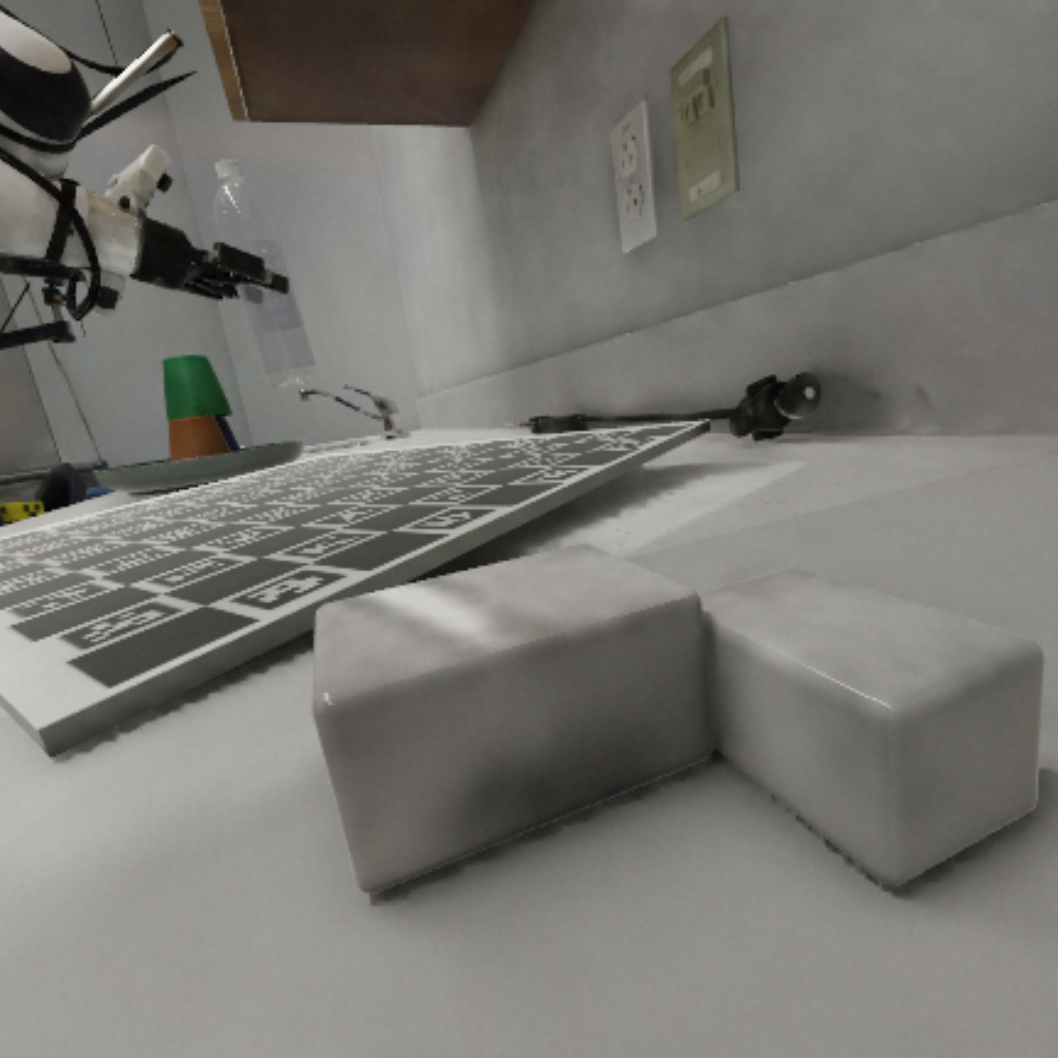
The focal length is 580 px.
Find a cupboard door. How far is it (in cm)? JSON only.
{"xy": [214, 28], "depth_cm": 64.8}
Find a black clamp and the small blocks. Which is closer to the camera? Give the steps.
Black clamp: at (770, 405), depth ≈ 37.6 cm
Small blocks: at (757, 662), depth ≈ 6.5 cm
Comparison: 6.5 < 37.6
Closer: small blocks
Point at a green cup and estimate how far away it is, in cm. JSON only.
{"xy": [187, 395], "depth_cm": 75.0}
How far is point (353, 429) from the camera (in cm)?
212.7
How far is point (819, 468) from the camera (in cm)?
27.2
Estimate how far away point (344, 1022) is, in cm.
5.0
